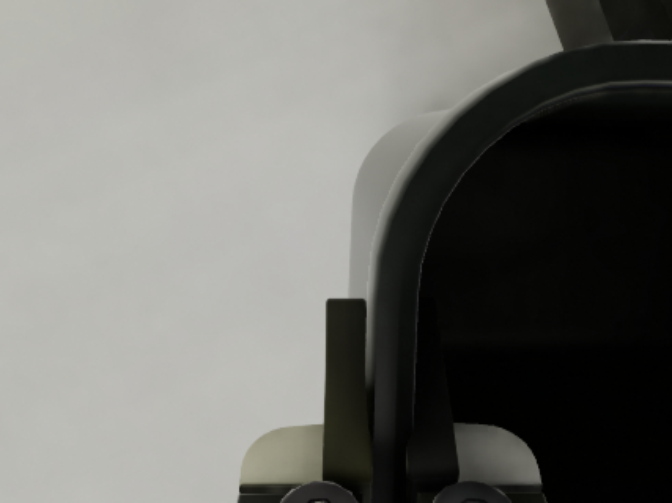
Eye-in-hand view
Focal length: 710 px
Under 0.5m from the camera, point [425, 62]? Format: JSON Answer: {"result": true}
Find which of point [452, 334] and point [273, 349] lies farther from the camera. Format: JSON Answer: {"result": "point [273, 349]"}
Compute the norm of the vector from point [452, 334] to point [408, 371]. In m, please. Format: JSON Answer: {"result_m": 0.175}
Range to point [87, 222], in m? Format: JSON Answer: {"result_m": 0.364}
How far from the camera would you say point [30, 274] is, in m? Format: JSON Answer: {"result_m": 0.379}
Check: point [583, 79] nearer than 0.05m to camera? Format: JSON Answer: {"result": false}
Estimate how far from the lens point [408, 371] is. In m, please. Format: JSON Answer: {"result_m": 0.101}
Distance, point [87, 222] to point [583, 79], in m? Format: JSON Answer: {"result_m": 0.315}
